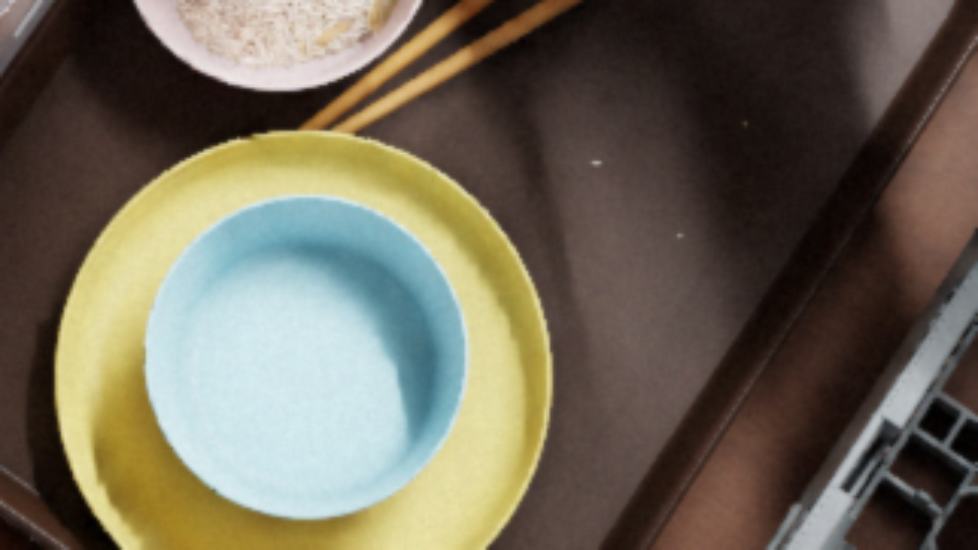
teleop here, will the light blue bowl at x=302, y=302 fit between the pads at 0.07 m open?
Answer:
No.
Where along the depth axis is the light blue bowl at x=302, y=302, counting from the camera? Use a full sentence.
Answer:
The depth of the light blue bowl at x=302, y=302 is 1.69 m.
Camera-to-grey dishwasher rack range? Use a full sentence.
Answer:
The depth of the grey dishwasher rack is 1.57 m.
